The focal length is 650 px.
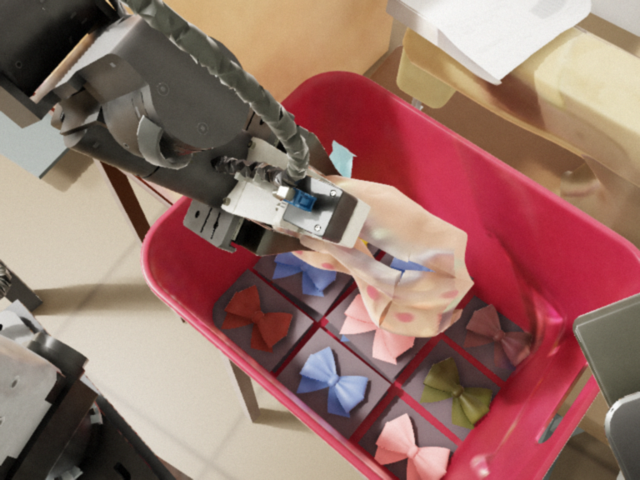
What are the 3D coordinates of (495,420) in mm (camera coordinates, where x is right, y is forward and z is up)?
(168, 626, -173)

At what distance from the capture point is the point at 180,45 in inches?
9.72

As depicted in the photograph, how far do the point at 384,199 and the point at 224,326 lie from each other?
284 millimetres

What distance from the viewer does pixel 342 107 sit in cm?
64.7

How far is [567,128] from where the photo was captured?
60.6cm

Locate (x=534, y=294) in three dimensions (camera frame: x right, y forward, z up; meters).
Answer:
(0.217, 0.659, -0.055)

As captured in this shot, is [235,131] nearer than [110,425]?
Yes

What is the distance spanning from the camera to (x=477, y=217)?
63.9 cm

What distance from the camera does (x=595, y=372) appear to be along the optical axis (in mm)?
118

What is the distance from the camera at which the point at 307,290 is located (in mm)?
690

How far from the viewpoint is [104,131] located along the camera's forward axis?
368 mm

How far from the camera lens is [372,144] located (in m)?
0.664

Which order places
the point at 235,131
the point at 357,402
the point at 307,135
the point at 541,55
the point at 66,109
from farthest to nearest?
1. the point at 357,402
2. the point at 541,55
3. the point at 307,135
4. the point at 66,109
5. the point at 235,131

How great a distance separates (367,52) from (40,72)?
52.6 centimetres

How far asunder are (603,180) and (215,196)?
1.312ft

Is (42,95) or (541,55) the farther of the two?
(541,55)

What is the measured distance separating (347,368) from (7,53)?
43.7 cm

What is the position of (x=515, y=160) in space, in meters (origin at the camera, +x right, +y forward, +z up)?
(0.234, 0.781, 0.095)

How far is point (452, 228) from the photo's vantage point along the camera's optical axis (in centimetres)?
47.1

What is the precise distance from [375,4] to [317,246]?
0.399 m

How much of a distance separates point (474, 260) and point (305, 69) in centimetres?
27.4

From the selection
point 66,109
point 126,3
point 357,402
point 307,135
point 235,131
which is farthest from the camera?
point 357,402

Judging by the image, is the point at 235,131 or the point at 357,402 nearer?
the point at 235,131
